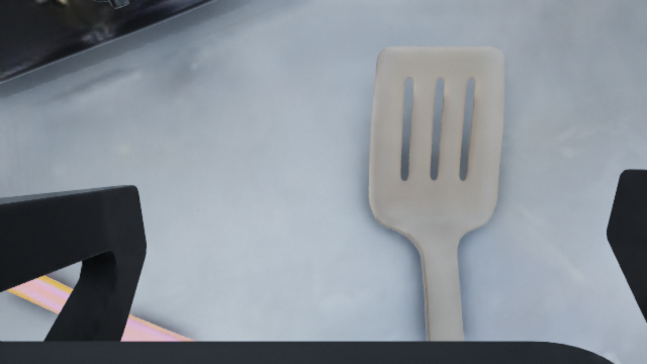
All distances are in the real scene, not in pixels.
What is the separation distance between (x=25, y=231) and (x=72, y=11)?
0.952 feet

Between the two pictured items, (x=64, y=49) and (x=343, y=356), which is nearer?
(x=343, y=356)

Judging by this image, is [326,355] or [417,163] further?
[417,163]

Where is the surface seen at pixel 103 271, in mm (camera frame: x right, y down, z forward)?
(-36, 15, 89)

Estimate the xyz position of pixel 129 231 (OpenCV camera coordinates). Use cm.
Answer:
(-3.4, 0.9, 9.6)

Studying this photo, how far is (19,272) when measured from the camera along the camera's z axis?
0.207ft

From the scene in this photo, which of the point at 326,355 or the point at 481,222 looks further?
the point at 481,222

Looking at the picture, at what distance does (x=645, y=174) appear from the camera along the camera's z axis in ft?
0.300

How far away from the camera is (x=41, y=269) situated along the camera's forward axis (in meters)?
0.068

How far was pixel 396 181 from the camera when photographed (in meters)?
0.315

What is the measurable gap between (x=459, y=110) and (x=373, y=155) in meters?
0.054

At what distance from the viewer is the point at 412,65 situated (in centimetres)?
29.6

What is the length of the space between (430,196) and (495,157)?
0.044m

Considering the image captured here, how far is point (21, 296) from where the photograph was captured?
0.986ft

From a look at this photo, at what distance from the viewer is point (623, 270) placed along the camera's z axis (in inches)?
3.87

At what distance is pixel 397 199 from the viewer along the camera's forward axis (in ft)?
1.041

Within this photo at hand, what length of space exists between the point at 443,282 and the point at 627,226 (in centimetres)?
20.9

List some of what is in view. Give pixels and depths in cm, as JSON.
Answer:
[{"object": "beige slotted spatula", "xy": [399, 203], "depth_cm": 31.8}]
